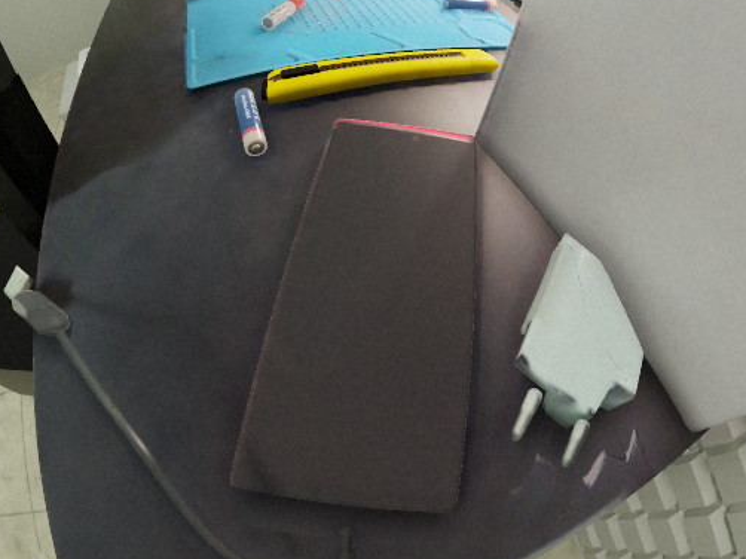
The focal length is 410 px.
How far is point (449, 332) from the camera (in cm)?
12.5
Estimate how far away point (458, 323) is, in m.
0.126
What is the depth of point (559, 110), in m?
0.124
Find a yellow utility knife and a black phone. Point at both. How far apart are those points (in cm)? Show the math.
Yellow utility knife: pixel (431, 63), depth: about 19.6 cm
Black phone: pixel (378, 363), depth: about 11.9 cm
Offset in the image plane: about 14.6 cm
Depth offset = 19.6 - 11.9 = 7.7 cm
Distance = sqrt(offset in the image plane^2 + depth offset^2) = sqrt(14.6^2 + 7.7^2) = 16.5 cm
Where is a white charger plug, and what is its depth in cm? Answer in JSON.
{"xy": [592, 351], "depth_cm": 11.3}
